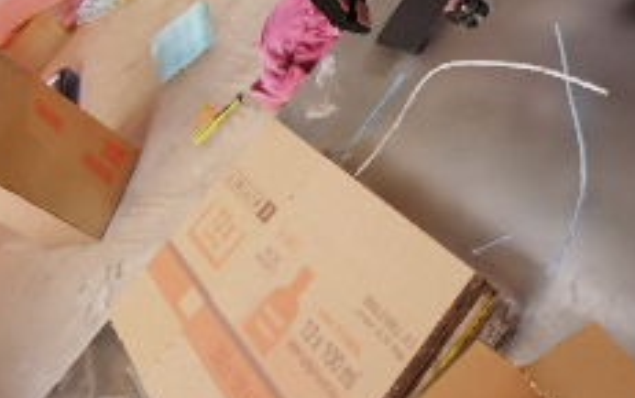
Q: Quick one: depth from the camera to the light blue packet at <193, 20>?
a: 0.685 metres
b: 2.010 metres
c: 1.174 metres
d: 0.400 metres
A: c
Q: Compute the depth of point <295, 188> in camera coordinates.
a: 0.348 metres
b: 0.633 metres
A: b
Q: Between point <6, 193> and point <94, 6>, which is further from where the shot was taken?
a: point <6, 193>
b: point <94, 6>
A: b
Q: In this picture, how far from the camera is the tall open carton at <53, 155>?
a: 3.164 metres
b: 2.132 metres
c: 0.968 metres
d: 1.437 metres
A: c
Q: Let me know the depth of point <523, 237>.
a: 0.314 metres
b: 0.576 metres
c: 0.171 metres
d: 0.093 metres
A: b
